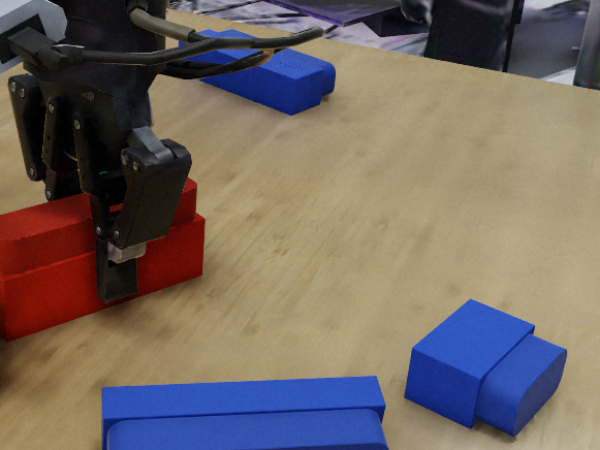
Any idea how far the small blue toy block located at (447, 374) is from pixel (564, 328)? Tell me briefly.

Just about 12.5 cm.

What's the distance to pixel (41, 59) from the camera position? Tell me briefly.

That's 41.8 cm.

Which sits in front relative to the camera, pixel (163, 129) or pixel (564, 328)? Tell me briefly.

Pixel (564, 328) is the nearer one.

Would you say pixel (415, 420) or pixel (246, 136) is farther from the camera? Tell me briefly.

Pixel (246, 136) is further.

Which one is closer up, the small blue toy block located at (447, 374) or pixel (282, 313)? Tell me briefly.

It's the small blue toy block located at (447, 374).

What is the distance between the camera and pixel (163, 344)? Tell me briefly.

Maybe 58.0 cm.

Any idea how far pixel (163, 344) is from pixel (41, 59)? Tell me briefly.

I get 20.7 cm.

